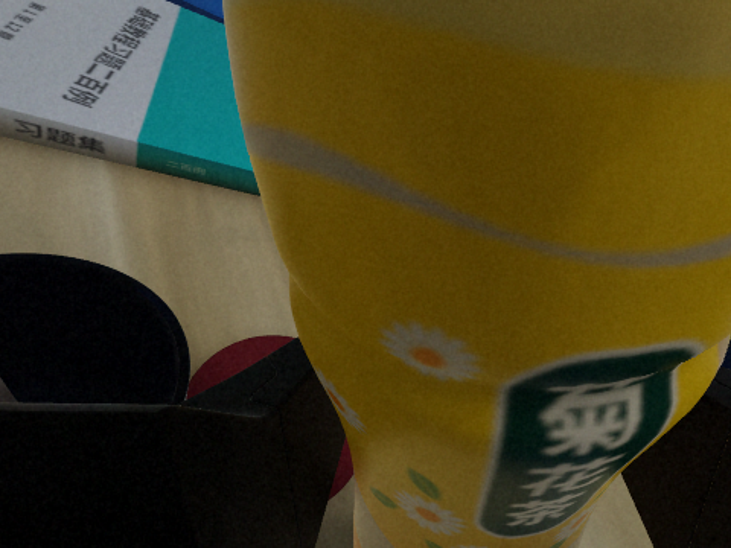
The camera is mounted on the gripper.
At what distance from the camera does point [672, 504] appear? 6.8 cm.
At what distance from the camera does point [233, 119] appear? 32.8 cm.
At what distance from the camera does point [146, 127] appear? 28.8 cm.
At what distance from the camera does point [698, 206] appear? 2.5 cm.
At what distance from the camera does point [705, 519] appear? 6.0 cm.
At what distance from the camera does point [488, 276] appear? 3.0 cm.
